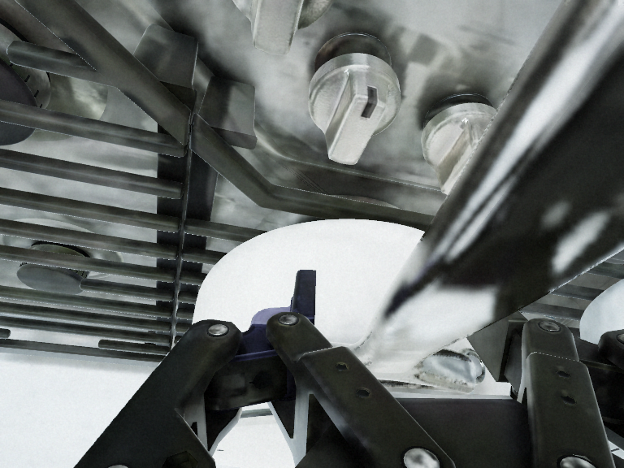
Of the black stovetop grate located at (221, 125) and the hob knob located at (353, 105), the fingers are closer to the hob knob.
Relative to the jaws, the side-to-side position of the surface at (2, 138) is 0.202 m left.
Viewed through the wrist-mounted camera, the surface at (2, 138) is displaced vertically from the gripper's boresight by 0.045 m up.
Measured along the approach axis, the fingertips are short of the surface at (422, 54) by 0.079 m.
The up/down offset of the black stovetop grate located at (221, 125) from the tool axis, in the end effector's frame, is 0.056 m up.
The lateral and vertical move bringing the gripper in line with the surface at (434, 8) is 0.026 m right and 0.106 m up.
